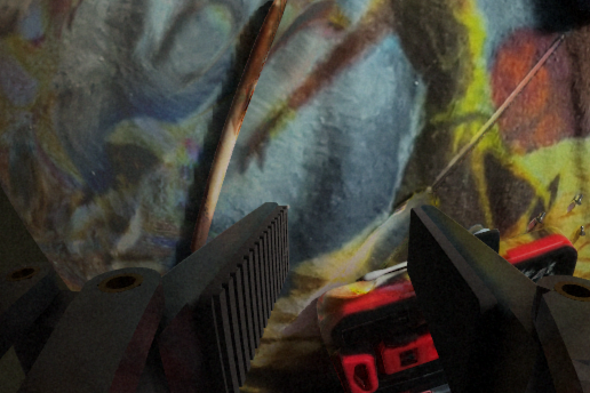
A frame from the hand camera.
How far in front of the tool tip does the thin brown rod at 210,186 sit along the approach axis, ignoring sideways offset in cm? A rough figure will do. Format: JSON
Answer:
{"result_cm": 4}
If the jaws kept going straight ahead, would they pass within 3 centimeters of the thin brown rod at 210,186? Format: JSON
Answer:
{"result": false}
